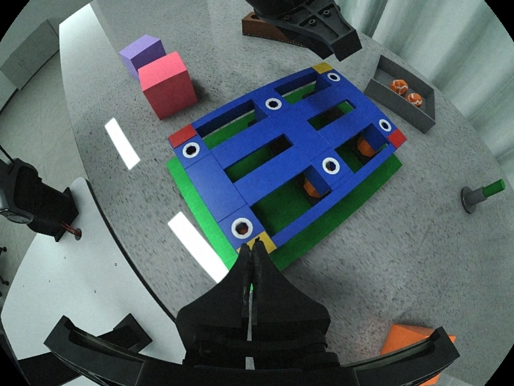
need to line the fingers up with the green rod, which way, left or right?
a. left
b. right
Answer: b. right
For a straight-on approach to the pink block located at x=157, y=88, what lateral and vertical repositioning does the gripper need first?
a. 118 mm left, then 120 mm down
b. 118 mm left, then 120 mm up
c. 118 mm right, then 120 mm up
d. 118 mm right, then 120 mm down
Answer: b. 118 mm left, then 120 mm up
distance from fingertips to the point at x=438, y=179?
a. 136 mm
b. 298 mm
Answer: b. 298 mm
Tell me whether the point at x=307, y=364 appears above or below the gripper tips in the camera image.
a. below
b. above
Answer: a. below
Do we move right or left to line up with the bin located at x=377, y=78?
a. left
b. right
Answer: b. right
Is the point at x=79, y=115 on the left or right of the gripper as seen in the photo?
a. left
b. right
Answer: a. left
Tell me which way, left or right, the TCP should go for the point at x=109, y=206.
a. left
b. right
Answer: a. left
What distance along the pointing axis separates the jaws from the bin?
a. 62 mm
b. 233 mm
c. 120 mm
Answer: b. 233 mm
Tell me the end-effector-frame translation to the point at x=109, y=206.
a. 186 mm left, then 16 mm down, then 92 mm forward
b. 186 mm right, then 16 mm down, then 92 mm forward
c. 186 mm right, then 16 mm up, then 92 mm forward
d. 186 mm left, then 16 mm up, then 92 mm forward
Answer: a. 186 mm left, then 16 mm down, then 92 mm forward
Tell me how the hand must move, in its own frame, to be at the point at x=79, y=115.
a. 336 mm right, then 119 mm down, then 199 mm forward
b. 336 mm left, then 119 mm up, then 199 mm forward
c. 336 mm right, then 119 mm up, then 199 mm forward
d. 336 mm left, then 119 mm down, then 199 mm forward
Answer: b. 336 mm left, then 119 mm up, then 199 mm forward
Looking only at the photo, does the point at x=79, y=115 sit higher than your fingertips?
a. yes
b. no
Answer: a. yes
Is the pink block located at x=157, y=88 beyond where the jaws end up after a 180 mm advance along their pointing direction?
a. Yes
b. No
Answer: b. No
